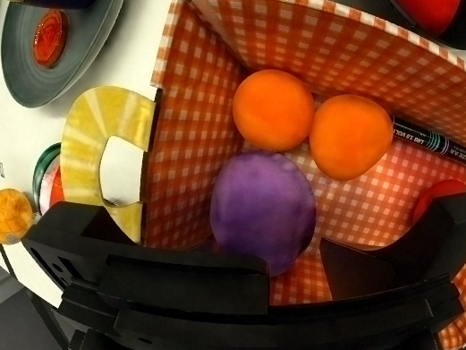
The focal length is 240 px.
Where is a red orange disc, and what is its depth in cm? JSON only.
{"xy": [44, 40], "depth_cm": 19.8}
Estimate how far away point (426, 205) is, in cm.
14.2
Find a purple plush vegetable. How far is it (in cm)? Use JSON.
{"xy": [249, 198], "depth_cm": 13.5}
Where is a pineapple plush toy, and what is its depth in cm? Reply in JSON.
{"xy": [9, 202], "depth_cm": 20.9}
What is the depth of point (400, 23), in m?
0.095
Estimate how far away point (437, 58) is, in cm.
7.5
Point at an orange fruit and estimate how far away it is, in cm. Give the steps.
Location: (270, 125)
Opposite edges: (244, 80), (303, 139)
Span in the image = sqrt((303 - 244)^2 + (139 - 80)^2) = 83 px
True span: about 5.0 cm
Distance = focal length * true span / span in the image = 240 * 5.0 / 83 = 14.5 cm
